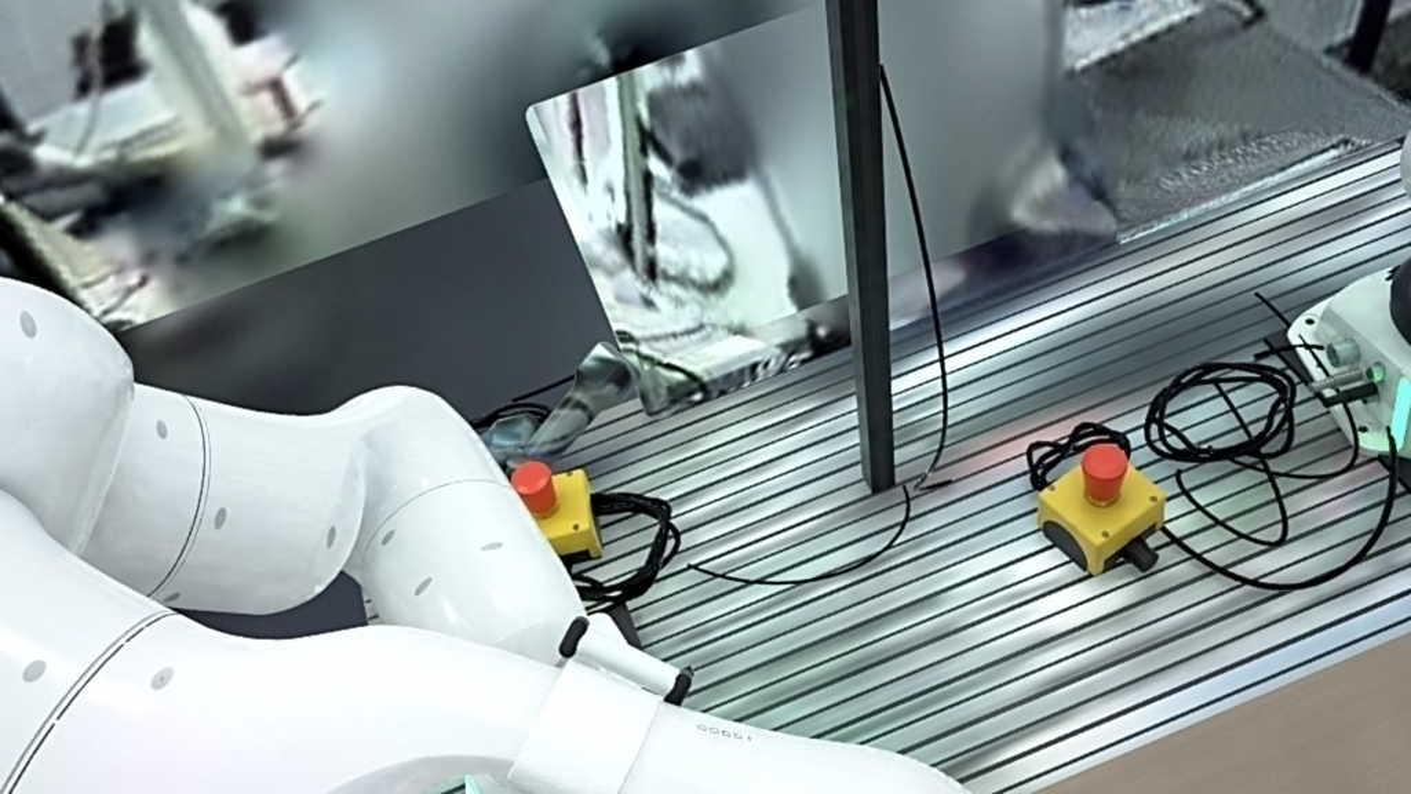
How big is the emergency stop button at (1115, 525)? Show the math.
True size: about 10.3 cm
Opposite edges: (1065, 475), (1154, 564)
Size in pixels = sqrt((1154 - 1065)^2 + (564 - 475)^2) = 126 px
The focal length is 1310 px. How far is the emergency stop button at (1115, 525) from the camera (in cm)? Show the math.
Distance = focal length * true size / size in pixels = 1310 * 10.3 / 126 = 107.1 cm
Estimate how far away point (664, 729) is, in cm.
43.0
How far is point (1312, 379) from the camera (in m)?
1.190
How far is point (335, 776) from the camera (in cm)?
41.0
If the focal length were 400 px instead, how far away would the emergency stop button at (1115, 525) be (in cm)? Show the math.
Distance = focal length * true size / size in pixels = 400 * 10.3 / 126 = 32.7 cm
